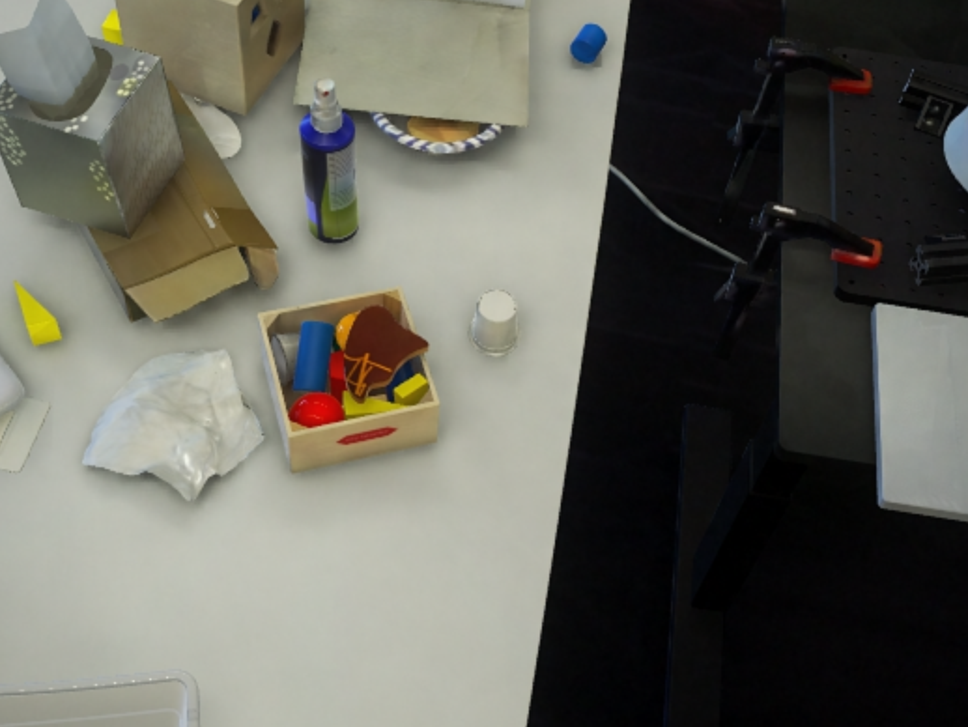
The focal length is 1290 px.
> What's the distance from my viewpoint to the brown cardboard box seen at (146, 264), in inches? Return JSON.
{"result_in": 46.0}
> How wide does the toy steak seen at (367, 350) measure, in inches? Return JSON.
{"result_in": 2.7}
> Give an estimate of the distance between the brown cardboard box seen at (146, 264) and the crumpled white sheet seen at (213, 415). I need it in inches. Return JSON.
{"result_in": 6.0}
